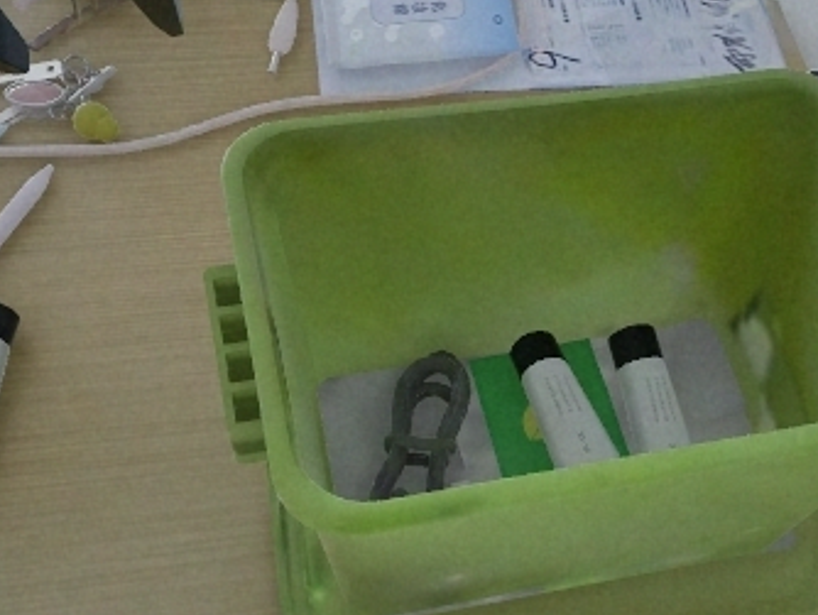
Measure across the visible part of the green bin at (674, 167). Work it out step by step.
True size ~ 21.3 cm
Edge pixels: (555, 93), (636, 575)
Size in the image = sqrt((636 - 555)**2 + (575 - 93)**2) = 489 px
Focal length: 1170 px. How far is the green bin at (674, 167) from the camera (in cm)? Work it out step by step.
Distance from the camera = focal length * true size / size in the image = 1170 * 21.3 / 489 = 51.0 cm
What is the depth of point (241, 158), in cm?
45.1
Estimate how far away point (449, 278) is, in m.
0.553
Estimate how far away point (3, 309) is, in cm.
58.0
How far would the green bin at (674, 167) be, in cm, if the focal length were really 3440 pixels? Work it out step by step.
Distance from the camera = focal length * true size / size in the image = 3440 * 21.3 / 489 = 149.8 cm
